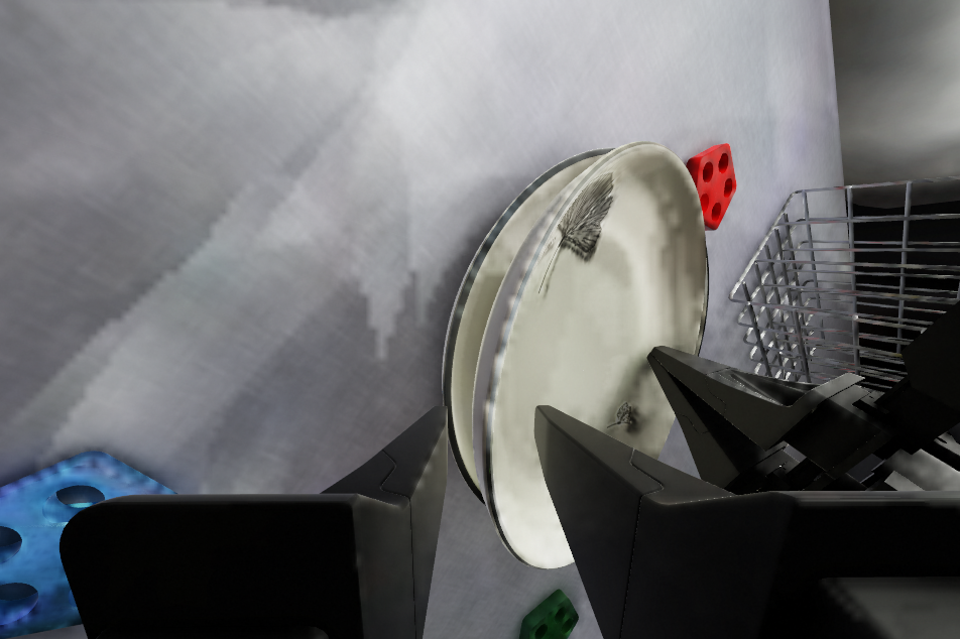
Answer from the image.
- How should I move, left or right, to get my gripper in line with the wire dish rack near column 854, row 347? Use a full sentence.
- To line up with the wire dish rack, the gripper must shift right.
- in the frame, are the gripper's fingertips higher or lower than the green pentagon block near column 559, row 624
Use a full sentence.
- In the frame, the gripper's fingertips appear higher than the green pentagon block near column 559, row 624.
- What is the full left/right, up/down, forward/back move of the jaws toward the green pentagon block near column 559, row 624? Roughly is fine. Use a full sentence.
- Getting the fingertips onto the green pentagon block near column 559, row 624 requires moving 6 centimetres to the right, 21 centimetres down and 9 centimetres forward.
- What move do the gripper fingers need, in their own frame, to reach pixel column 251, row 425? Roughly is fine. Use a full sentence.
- Relative to the jaws and in their own frame, pixel column 251, row 425 is 8 centimetres to the left, 1 centimetre down and 1 centimetre forward.
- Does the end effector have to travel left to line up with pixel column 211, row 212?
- Yes
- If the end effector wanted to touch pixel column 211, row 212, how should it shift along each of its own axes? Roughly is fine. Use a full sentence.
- The fingertips will meet pixel column 211, row 212 after a gripper-frame move of 8 centimetres to the left, 6 centimetres up and 1 centimetre forward.
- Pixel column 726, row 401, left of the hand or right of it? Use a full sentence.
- Compared with the jaws, pixel column 726, row 401 is off to the right.
